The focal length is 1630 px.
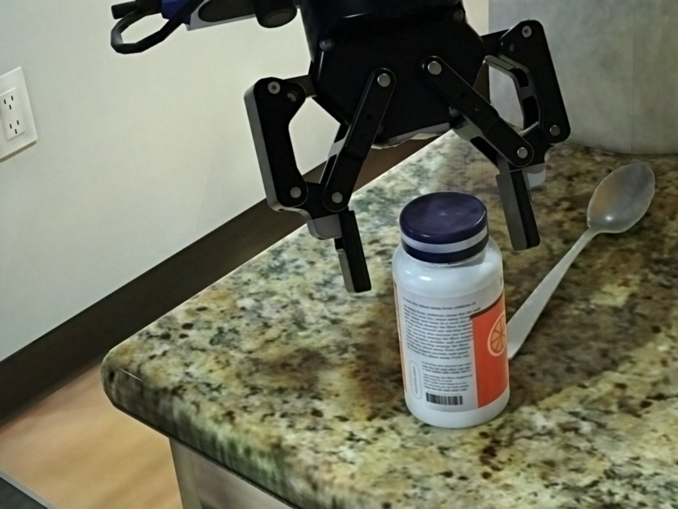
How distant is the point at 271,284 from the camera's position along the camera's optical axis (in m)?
0.89

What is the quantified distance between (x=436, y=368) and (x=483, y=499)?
6.5cm

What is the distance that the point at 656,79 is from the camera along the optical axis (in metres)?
0.93

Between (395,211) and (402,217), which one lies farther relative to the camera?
(395,211)

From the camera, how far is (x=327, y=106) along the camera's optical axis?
75.4 centimetres

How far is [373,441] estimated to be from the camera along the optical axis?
0.77 m

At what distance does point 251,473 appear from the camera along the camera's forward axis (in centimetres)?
78.8

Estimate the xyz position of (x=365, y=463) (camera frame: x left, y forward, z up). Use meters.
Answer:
(-0.012, 0.757, -0.097)

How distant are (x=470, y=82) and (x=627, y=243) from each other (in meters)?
0.18

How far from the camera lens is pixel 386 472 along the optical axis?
75.0cm

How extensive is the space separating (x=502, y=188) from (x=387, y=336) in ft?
0.37

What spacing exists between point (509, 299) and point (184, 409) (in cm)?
18.0

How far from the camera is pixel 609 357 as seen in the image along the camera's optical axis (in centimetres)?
80.5

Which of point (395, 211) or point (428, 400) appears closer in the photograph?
point (428, 400)

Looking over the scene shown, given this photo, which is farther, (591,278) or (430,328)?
(591,278)

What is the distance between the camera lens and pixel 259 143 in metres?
0.74

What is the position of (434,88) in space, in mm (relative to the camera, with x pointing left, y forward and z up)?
(-43, 746, 76)
